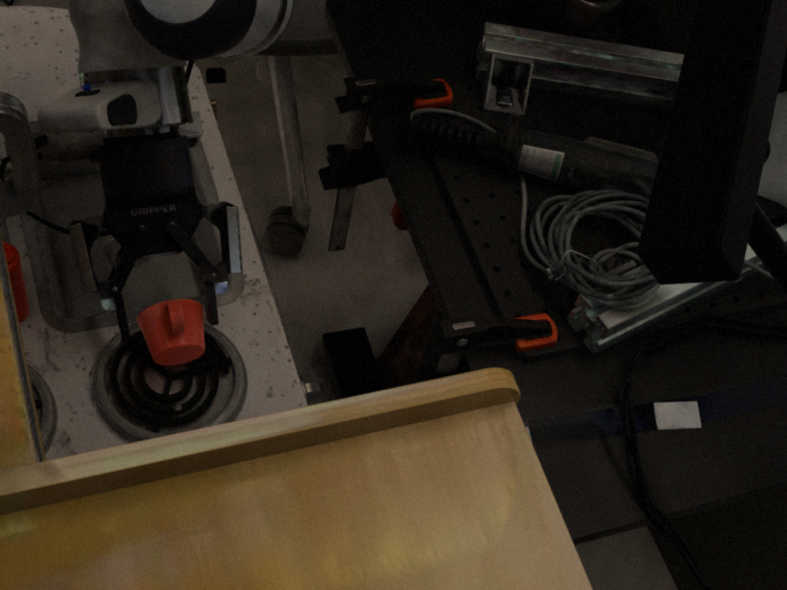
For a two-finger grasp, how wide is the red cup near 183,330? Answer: 5.1 cm
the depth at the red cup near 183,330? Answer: 97.3 cm
